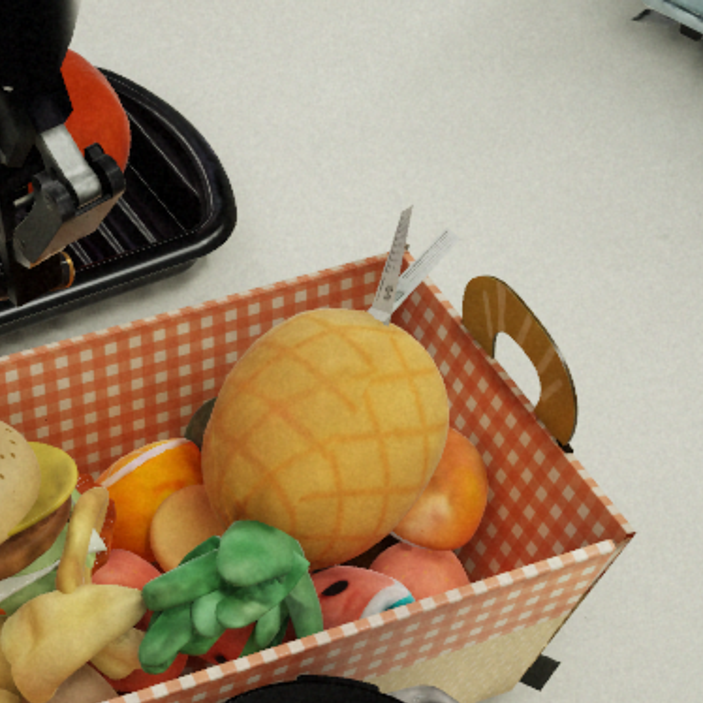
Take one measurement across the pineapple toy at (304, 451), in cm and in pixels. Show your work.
Actual size: about 8.4 cm
Opposite edges: (214, 406), (413, 506)
Size in the image = sqrt((413 - 214)^2 + (506 - 406)^2) = 223 px
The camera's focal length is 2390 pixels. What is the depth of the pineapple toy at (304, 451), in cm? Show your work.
Distance from the camera = focal length * actual size / size in the image = 2390 * 8.4 / 223 = 90.0 cm
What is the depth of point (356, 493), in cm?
88.1
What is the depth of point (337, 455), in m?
0.879
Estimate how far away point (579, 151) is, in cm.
120.5
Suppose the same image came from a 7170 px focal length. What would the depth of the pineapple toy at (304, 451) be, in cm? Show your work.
Distance from the camera = focal length * actual size / size in the image = 7170 * 8.4 / 223 = 270.1 cm
